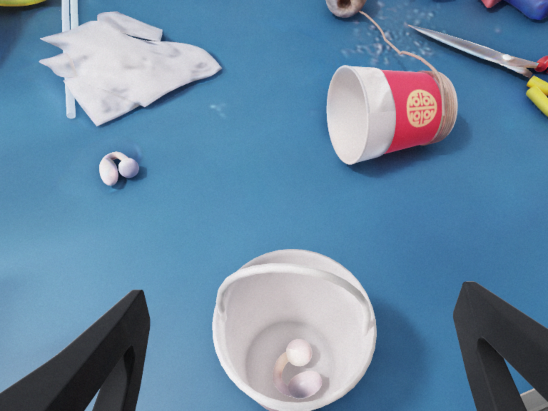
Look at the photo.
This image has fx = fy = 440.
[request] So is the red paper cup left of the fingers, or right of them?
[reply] right
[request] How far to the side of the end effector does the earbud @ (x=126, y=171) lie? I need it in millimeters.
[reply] left by 120 mm
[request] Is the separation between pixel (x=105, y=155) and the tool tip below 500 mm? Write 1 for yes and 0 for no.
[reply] 1
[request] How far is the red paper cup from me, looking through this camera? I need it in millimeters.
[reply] 308 mm
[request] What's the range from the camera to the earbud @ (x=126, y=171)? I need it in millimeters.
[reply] 333 mm
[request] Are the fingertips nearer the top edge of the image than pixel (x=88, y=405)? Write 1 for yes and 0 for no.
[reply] 1
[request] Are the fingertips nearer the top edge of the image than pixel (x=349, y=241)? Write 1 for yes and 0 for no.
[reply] 0
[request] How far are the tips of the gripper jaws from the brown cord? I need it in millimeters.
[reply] 243 mm
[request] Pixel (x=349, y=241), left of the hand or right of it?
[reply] right
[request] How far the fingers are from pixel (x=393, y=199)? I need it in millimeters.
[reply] 228 mm
